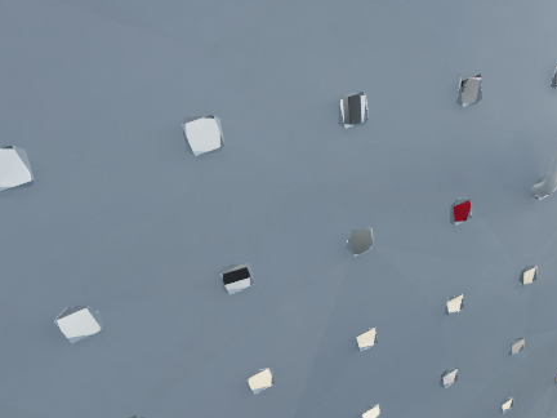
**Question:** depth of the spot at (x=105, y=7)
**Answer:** 45 millimetres

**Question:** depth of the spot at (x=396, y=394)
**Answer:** 85 millimetres

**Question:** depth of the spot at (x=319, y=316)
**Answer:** 70 millimetres

